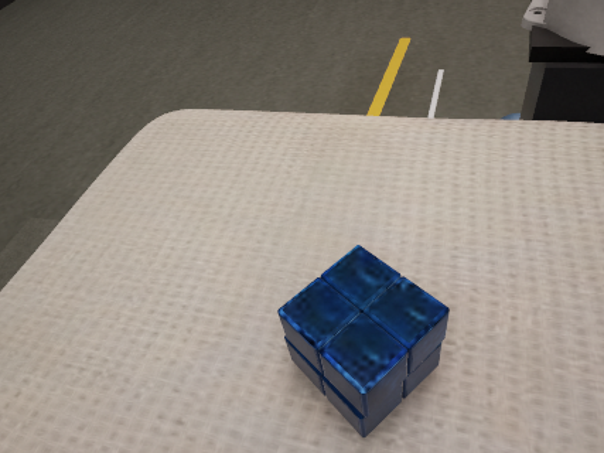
Could you tell me how far apart the dark blue cube at <352, 360> and pixel <440, 324> really are? In millimeters, please.
about 47 mm

From the camera, how far is pixel <443, 330>? In millimeters, please.
about 228 mm

What distance is pixel <440, 324> from the camera at? In millimeters, please.
about 220 mm

Pixel <323, 390> from pixel <406, 282>, distance? In millimeters, please.
about 75 mm

From the camera's point of view, is pixel <323, 390> or pixel <396, 373> farther away?
pixel <323, 390>

From where this photo was taken, how far away is the dark blue cube at <352, 360>? In millimeters, please.
about 208 mm

